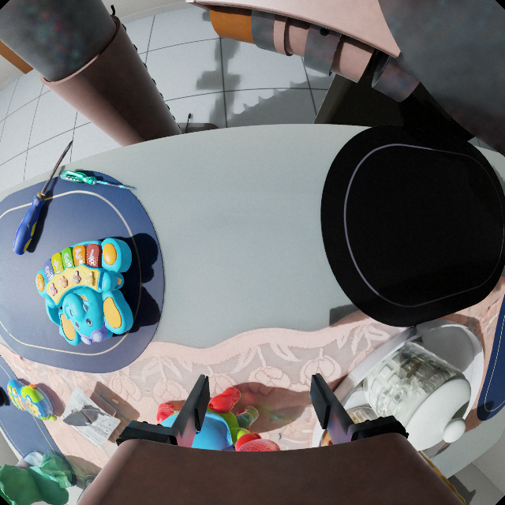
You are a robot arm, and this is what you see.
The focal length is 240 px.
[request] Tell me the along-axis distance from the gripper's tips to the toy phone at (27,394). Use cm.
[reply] 7.5 cm from the fingertips.
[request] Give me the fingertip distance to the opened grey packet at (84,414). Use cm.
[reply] 31.2 cm.
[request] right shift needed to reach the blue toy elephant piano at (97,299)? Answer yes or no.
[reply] no
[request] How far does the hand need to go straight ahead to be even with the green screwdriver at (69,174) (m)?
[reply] It's 0.092 m.
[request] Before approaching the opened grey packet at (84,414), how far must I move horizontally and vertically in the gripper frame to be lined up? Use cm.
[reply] The gripper should go 26.4 cm to the left and 14.5 cm down.
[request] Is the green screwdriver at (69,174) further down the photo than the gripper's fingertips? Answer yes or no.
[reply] No.
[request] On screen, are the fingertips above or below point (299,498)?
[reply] In the shot, the fingertips are above point (299,498).
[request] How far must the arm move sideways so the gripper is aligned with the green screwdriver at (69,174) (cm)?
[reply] Looks like 26.1 cm to the left.
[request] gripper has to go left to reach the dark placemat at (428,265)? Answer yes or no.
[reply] no
